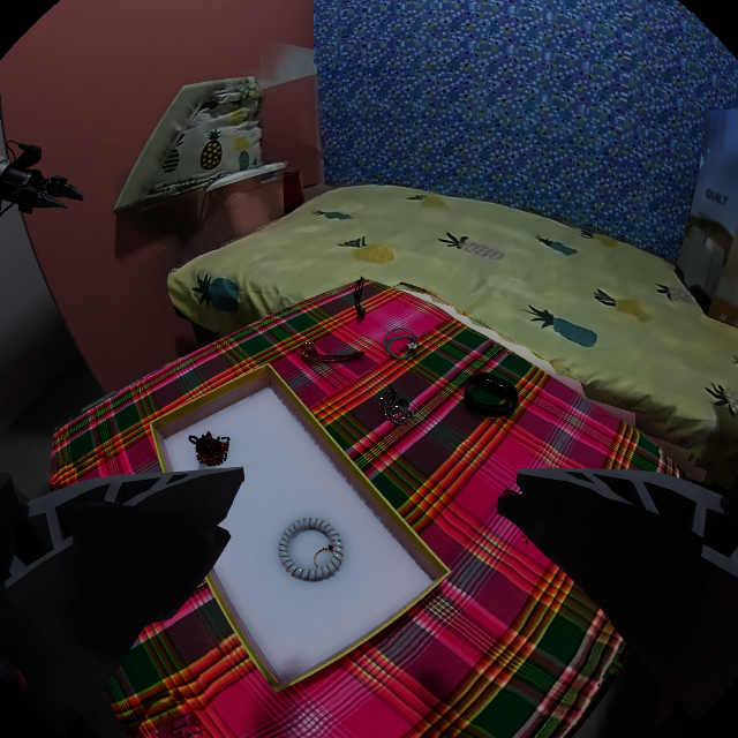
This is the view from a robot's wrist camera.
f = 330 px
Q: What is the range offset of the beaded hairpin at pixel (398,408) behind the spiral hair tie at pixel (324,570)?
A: It's 14.1 cm deeper.
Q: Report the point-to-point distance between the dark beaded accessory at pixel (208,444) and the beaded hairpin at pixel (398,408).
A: Somewhere around 20.7 cm.
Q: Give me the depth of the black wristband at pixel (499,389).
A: The camera is 37.4 cm from the black wristband at pixel (499,389).
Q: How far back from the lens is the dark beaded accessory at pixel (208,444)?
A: Maybe 30.1 cm.
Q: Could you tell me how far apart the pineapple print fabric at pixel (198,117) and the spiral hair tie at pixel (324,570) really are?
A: roughly 118.4 cm
